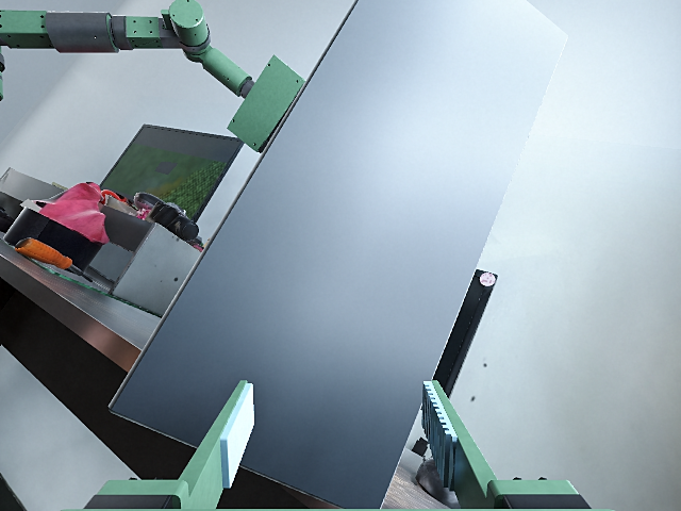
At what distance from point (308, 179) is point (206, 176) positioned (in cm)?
108.2

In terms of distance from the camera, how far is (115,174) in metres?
1.450

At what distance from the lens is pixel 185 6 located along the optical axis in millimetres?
645

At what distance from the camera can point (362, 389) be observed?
0.251 metres

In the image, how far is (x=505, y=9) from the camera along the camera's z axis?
33.0 centimetres

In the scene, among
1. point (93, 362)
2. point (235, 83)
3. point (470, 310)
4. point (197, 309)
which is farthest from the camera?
point (93, 362)

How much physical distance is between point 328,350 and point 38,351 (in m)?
1.368

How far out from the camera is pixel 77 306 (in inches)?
20.01

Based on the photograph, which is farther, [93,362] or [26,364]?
[26,364]

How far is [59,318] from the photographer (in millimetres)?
503

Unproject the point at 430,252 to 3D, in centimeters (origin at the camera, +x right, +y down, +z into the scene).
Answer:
(6.3, -0.2, 27.9)

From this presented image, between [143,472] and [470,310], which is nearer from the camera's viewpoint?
[470,310]

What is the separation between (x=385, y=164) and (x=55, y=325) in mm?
1377

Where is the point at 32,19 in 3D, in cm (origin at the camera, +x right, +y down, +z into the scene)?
(-48.5, -37.1, 63.0)

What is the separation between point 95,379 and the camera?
3.580 feet

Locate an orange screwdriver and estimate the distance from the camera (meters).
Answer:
(36,252), 0.758 meters

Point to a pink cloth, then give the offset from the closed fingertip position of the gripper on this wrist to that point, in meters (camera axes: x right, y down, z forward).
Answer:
(83, 200), offset (-0.644, -0.213, 0.800)

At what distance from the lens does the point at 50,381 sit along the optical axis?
115.4 centimetres

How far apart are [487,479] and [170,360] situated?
0.167 metres
